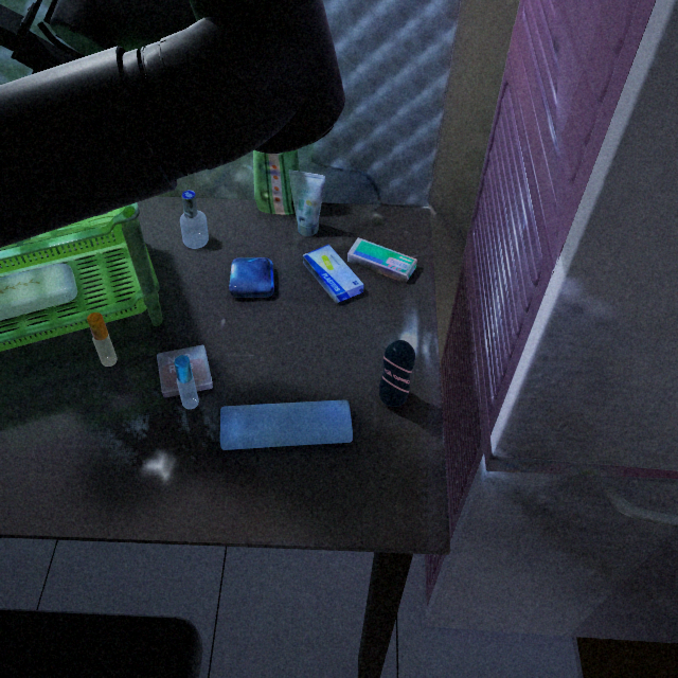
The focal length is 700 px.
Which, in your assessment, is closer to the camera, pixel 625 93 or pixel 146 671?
pixel 625 93

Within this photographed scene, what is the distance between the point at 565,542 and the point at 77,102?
1009 mm

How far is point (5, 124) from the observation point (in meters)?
0.373

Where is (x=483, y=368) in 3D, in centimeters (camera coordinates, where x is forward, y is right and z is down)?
(101.3, 20.9, 4.2)

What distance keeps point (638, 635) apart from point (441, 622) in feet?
1.349

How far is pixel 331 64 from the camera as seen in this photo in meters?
0.434

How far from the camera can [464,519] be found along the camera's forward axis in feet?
3.610

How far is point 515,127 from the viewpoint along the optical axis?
2.895ft

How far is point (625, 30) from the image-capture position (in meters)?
0.535

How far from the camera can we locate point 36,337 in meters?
0.973

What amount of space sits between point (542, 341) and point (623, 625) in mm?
975

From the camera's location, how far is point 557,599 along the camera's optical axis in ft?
4.356

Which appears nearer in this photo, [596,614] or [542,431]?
[542,431]

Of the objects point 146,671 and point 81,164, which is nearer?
point 81,164

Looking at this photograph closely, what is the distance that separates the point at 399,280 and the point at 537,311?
0.358m

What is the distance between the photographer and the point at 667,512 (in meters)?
1.011

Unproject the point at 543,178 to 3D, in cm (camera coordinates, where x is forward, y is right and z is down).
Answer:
(73.7, 21.5, -16.8)
